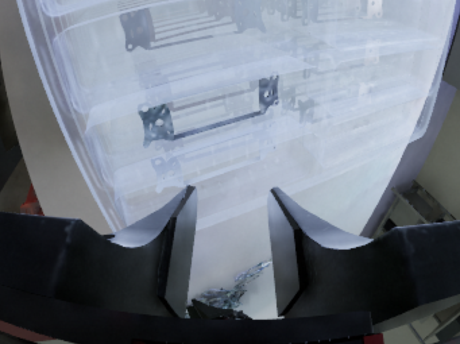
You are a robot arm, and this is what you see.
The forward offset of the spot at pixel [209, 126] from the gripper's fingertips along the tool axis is 66mm.
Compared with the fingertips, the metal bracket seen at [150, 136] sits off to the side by 54mm to the left.
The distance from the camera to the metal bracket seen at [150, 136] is 191mm.
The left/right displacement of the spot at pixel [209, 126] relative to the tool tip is 15mm to the left.
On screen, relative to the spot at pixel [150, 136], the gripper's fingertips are lower.
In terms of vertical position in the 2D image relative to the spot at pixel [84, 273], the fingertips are further up.
